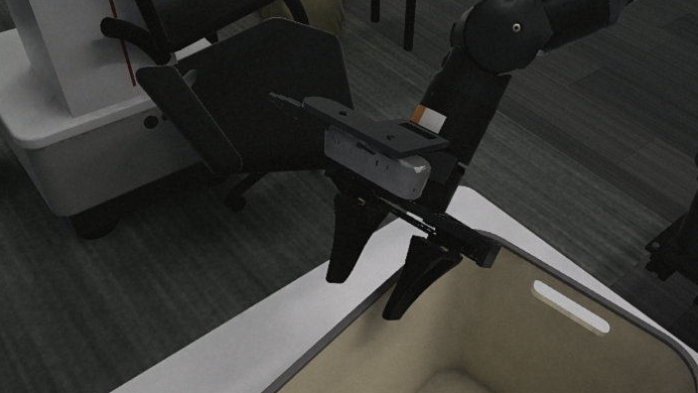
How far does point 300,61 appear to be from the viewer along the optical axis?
5.524 feet

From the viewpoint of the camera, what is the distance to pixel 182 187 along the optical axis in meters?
1.941

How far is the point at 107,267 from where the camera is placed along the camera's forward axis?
70.90 inches

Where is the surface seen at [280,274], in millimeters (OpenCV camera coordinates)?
(-184, 213, 1772)

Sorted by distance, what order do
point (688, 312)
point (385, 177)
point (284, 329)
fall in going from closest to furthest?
point (385, 177) → point (284, 329) → point (688, 312)

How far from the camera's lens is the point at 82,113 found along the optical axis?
1599 mm

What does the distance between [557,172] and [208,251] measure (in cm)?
113.2

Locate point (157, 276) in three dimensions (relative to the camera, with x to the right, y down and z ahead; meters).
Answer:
(-0.509, 0.215, 1.775)

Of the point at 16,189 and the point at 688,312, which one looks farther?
the point at 16,189

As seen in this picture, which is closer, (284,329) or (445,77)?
(445,77)

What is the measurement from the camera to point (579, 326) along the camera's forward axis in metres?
0.543

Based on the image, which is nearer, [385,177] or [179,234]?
[385,177]

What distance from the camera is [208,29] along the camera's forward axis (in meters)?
1.611

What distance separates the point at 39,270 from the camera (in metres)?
1.797

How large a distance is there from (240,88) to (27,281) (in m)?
0.774

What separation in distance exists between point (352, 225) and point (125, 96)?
1.283 metres

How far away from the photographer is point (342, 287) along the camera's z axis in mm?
792

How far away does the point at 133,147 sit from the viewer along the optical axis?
1.722 metres

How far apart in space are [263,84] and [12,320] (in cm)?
85.7

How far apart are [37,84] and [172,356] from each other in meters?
1.226

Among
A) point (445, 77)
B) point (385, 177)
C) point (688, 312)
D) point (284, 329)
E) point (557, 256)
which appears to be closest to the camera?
point (385, 177)

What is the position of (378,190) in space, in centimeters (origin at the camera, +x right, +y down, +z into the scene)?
(2.2, -0.4, 47.7)

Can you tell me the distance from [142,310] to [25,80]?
65.9 cm
